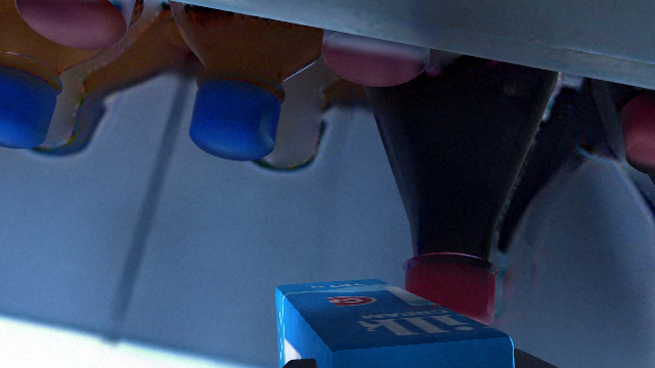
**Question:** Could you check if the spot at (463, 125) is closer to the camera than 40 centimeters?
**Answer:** yes

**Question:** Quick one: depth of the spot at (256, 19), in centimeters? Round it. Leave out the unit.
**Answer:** 27

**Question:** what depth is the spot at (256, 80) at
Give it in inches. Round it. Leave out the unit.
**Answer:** 11

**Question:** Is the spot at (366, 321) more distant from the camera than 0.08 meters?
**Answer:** yes

